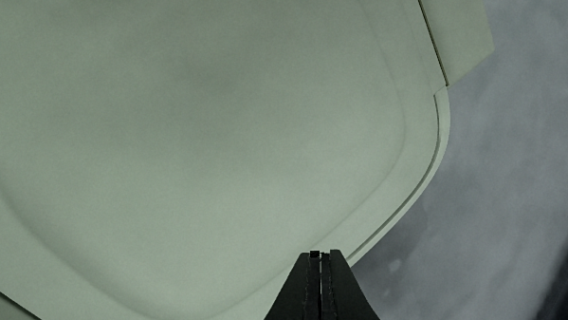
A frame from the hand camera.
<question>Quick check: fingertips to the spot at pixel (81, 187), along the approach axis, how far, in mm? Answer in JSON.</question>
<answer>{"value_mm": 52}</answer>
<question>Still short of the spot at pixel (22, 242) after the jaws advance 70 mm straight ahead? Answer in JSON.</question>
<answer>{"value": false}</answer>
<question>Say whether the arm needs to shift left or right to align with the spot at pixel (81, 187). Answer in JSON.</question>
<answer>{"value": "left"}</answer>
<question>what is distance of the spot at pixel (279, 59) to the camera
(in mm) Answer in JSON.</question>
<answer>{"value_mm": 167}</answer>
<question>Please say whether the spot at pixel (22, 242) lies to the right of the robot's hand. Answer in JSON.</question>
<answer>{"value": false}</answer>
